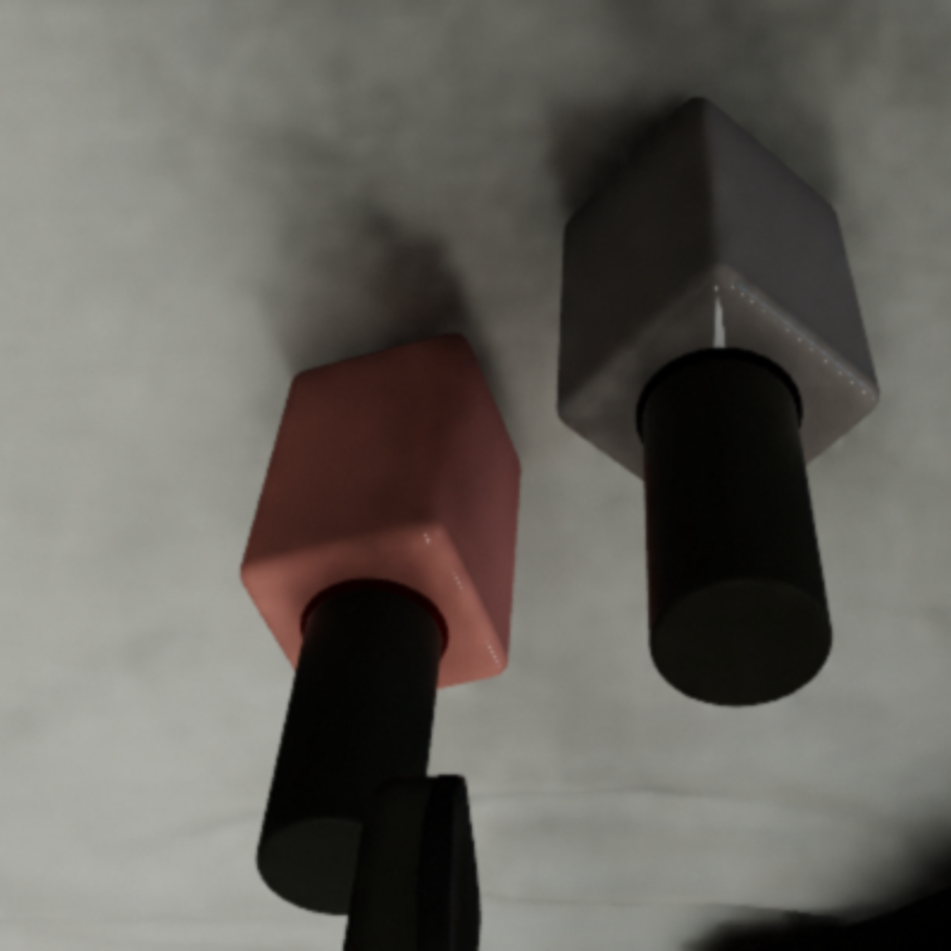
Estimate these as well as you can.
whats the distance to the dark grey nail polish bottle seen at 635,275 from the gripper fingers
(Unit: centimeters)
Answer: About 7.2 cm.
gripper to the coral nail polish bottle seen at 406,430: go left or go right?
Answer: Easy: left.
aim check on the spot at 894,635, tolerance 4 cm
Reply YES or NO.
Answer: NO
